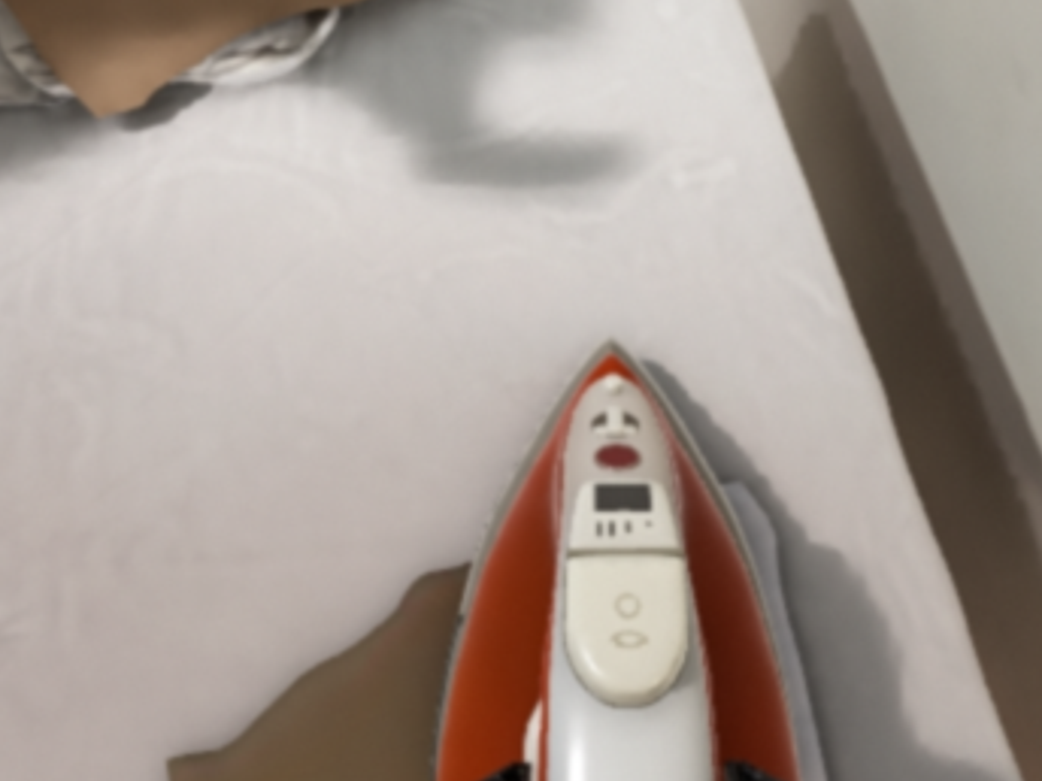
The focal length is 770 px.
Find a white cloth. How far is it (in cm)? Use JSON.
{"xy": [237, 65], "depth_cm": 36.6}
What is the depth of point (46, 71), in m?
0.35
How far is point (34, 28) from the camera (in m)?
0.35
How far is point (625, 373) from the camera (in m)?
0.27
